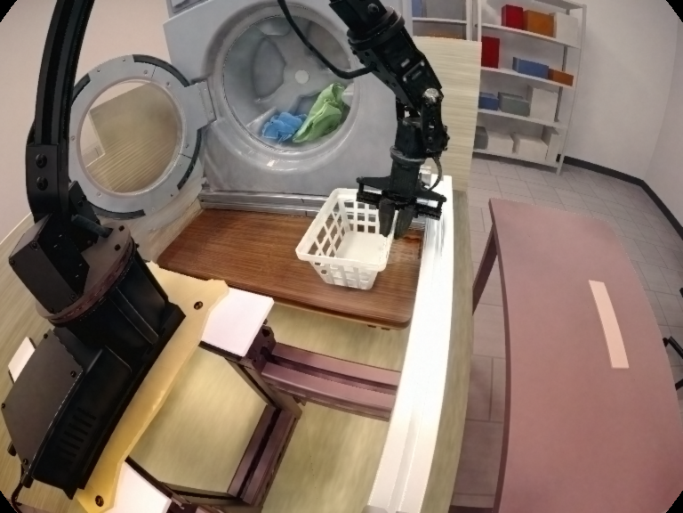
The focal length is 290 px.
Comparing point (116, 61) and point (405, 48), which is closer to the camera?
point (405, 48)

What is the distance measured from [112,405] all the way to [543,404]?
0.513 meters

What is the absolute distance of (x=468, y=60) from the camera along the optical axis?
0.508 m

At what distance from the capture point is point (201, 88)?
0.367 meters

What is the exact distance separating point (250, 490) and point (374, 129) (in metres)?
0.483

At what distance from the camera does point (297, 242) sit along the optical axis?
1.415 feet

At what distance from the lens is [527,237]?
0.583 m

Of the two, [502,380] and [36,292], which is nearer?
[36,292]

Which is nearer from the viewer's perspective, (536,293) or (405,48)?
(405,48)

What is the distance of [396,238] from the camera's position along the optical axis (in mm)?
332

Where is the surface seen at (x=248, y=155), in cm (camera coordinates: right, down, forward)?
(-15.8, -17.2, 44.8)

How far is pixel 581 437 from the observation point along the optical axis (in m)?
0.255

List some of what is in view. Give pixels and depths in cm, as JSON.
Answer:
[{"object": "green cloth", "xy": [316, 125], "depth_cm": 43.5}, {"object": "blue cloth", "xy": [283, 131], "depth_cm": 43.4}, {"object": "white plastic basket", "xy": [357, 264], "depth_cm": 29.2}]

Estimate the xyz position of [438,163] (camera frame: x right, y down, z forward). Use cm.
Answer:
(9.4, -9.0, 25.5)

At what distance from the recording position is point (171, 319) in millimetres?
196

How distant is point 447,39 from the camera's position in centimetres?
49.0

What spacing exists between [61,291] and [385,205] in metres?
0.299

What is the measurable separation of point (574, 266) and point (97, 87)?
92.5 centimetres
